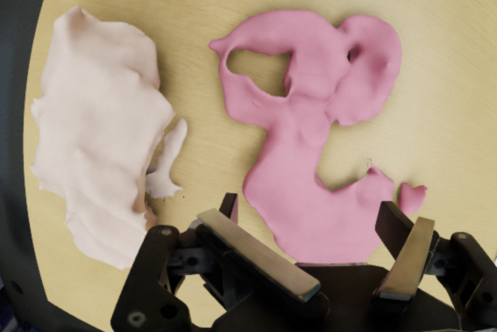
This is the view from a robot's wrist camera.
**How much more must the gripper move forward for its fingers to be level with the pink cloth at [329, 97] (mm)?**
92 mm.

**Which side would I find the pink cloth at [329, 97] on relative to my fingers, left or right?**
Right.

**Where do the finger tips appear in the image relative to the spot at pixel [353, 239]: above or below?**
Above.

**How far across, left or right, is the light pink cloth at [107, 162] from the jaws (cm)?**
Left by 15.2 cm.

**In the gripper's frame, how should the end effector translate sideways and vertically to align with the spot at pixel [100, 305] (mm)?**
Left by 324 mm / down by 278 mm.

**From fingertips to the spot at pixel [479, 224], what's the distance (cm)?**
32.9 cm.

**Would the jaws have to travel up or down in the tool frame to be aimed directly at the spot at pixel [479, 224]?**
Down.

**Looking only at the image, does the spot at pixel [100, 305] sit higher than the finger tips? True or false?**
False.

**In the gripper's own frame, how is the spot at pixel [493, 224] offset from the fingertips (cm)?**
Right by 32.6 cm / down by 12.1 cm / forward by 11.7 cm.

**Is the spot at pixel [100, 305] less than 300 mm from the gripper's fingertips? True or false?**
False.

